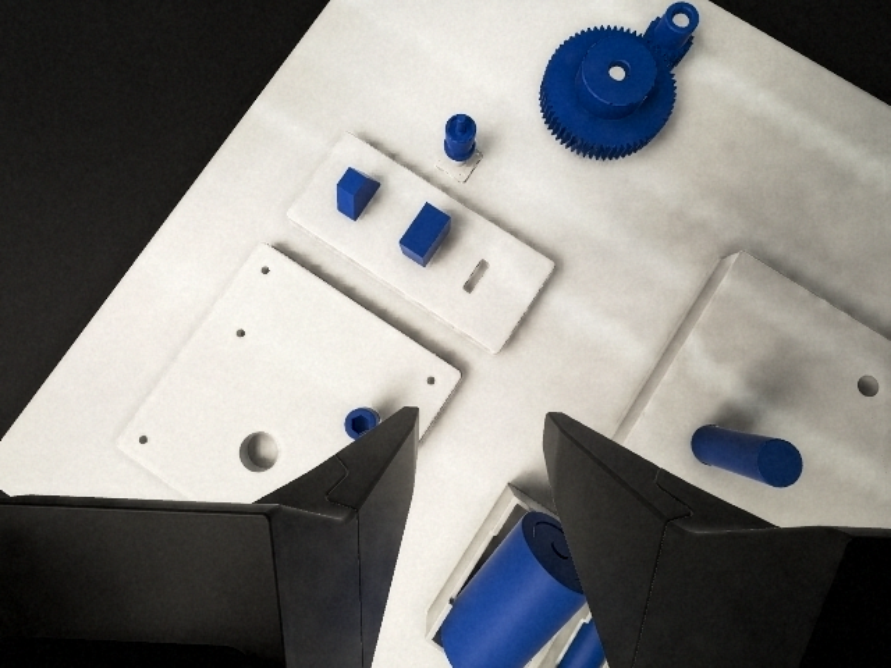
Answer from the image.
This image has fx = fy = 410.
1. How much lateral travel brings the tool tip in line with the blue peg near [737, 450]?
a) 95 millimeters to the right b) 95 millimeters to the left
a) 95 millimeters to the right
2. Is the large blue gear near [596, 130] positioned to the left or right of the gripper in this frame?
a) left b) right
b) right
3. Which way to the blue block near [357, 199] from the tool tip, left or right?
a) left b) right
a) left
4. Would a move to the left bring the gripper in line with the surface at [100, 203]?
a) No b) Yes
b) Yes
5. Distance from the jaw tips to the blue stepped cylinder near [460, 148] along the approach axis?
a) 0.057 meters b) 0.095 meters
b) 0.095 meters
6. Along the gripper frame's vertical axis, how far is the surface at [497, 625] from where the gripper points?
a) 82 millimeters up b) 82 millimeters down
b) 82 millimeters down
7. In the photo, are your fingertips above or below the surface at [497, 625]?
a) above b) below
a) above
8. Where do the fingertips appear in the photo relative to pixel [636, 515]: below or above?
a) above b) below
a) above
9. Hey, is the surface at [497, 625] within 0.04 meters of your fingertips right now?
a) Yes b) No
b) No
